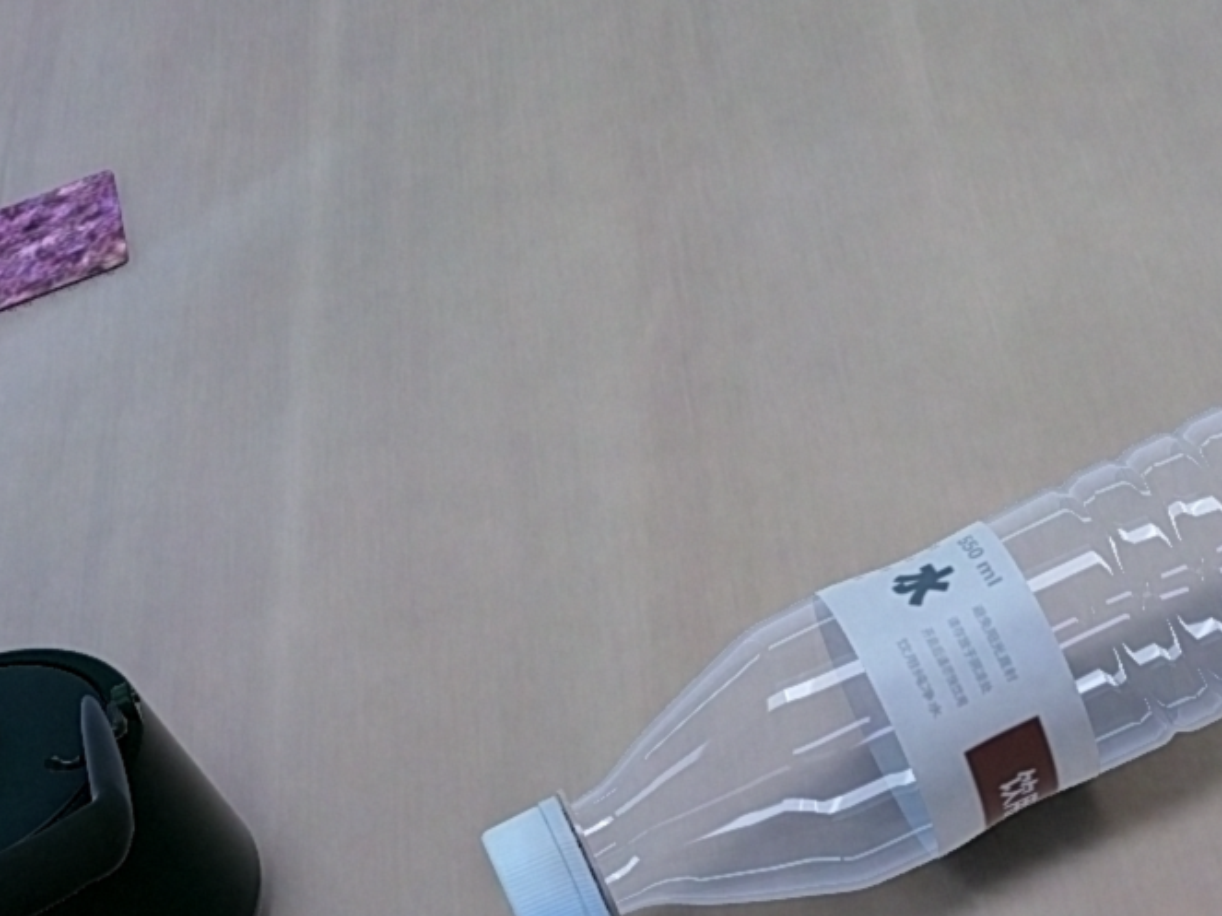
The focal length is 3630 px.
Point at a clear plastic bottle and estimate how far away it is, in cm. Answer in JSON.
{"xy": [1149, 625], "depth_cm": 74.0}
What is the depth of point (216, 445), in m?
0.95
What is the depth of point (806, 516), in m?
0.87
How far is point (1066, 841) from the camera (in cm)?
76.0
